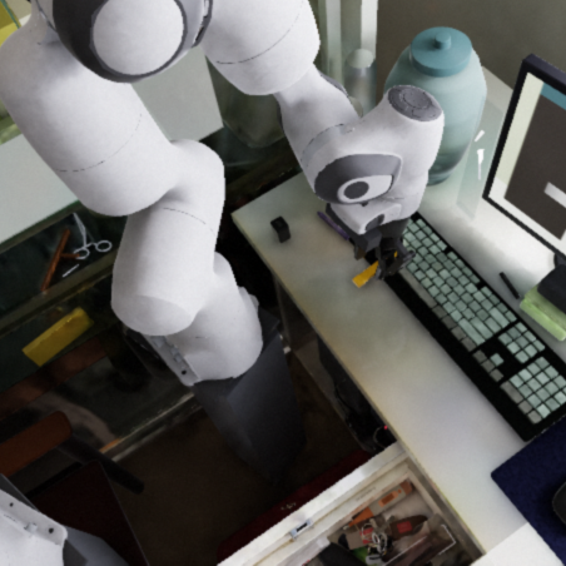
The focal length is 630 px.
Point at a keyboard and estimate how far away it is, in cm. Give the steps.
Pixel: (509, 342)
Opposite edges: (449, 355), (505, 301)
Apparent size = √((505 − 449)² + (355 − 301)²) = 78 px
True size ≈ 12.8 cm
Depth = focal length × true size / apparent size = 630 × 12.8 / 78 = 103.4 cm
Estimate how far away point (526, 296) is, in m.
0.993
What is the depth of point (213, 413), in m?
1.304
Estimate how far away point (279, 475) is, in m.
1.625
